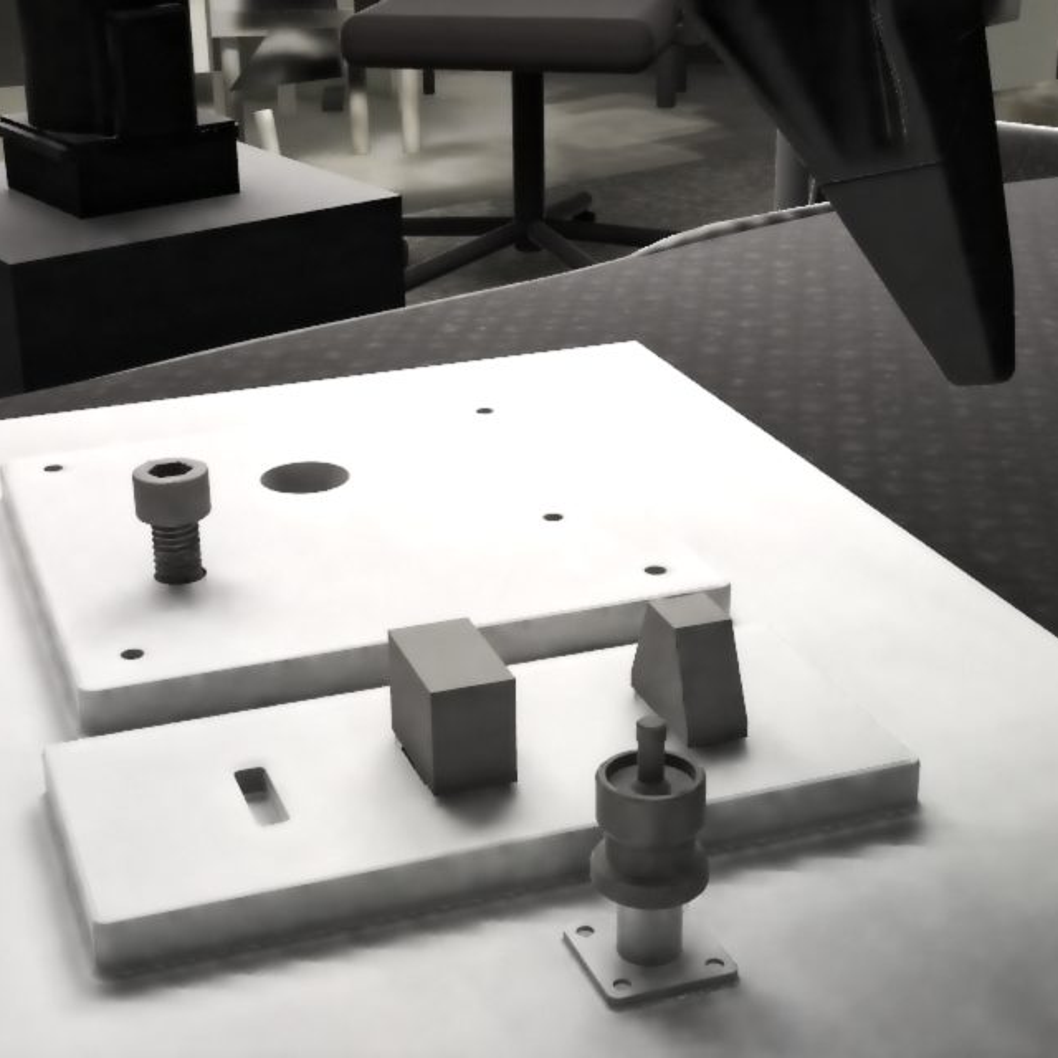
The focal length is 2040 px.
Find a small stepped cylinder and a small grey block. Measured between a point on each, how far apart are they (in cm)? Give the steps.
Small stepped cylinder: pixel (650, 868), depth ≈ 24.7 cm
Small grey block: pixel (695, 638), depth ≈ 29.1 cm
Offset across the image ≈ 2.7 cm
Depth offset = 29.1 − 24.7 = 4.4 cm
Straight-line distance = √(offset across the image² + depth offset²) = √(2.7² + 4.4²) = 5.2 cm
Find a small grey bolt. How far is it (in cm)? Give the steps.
Position in the image: (182, 493)
Edges: (169, 458), (178, 585)
Apparent span = √((178 − 169)² + (585 − 458)²) = 127 px
Actual span ≈ 2.2 cm
Distance = focal length × actual span ÷ apparent span = 2040 × 2.2 ÷ 127 = 35.3 cm
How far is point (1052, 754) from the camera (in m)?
0.305
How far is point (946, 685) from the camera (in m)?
0.327
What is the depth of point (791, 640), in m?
0.343
